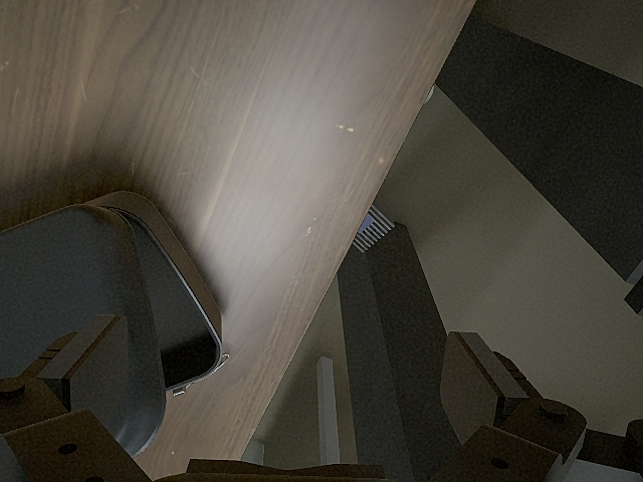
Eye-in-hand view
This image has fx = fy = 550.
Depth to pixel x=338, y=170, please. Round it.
40 centimetres.
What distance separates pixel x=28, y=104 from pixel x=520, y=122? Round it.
58 centimetres.
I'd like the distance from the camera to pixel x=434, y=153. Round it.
131 centimetres.
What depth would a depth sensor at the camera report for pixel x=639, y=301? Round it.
45 centimetres.
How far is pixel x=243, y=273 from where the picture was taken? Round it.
44 centimetres.
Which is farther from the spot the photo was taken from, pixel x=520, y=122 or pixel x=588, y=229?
Pixel x=520, y=122.
